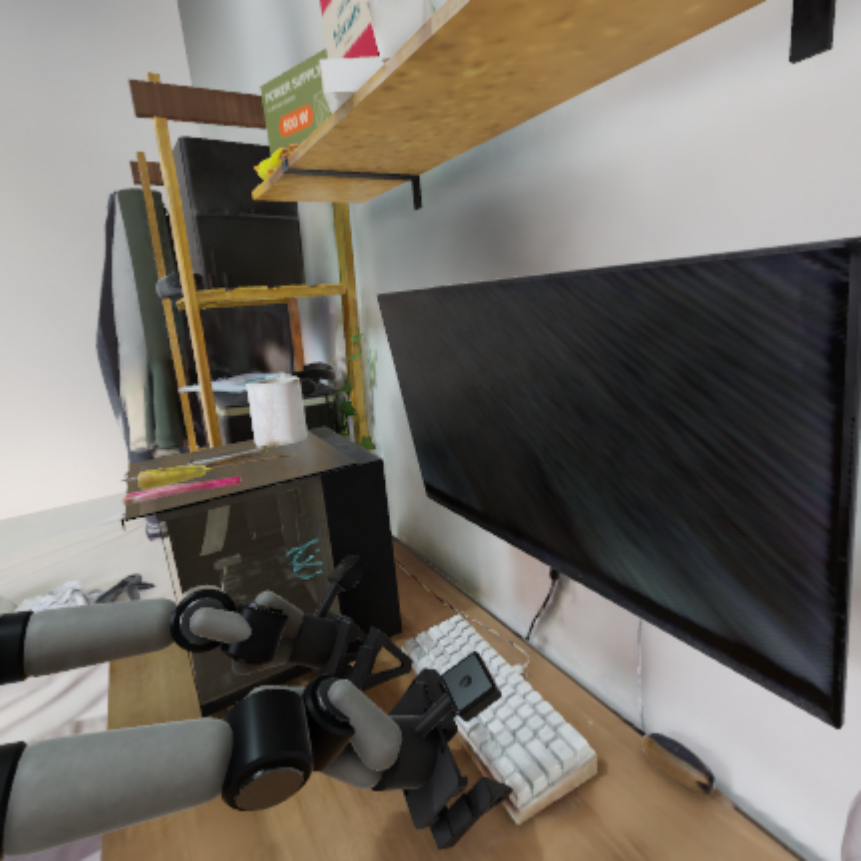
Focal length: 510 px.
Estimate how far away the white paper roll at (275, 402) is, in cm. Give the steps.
Actual size: about 11.0 cm
Edge pixels: (272, 377), (282, 445)
Size in pixels = sqrt((282 - 272)^2 + (445 - 377)^2) = 69 px
Depth = focal length * actual size / size in pixels = 510 * 11.0 / 69 = 81.3 cm
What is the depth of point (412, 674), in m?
0.712
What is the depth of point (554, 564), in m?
0.501
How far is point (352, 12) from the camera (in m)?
0.609
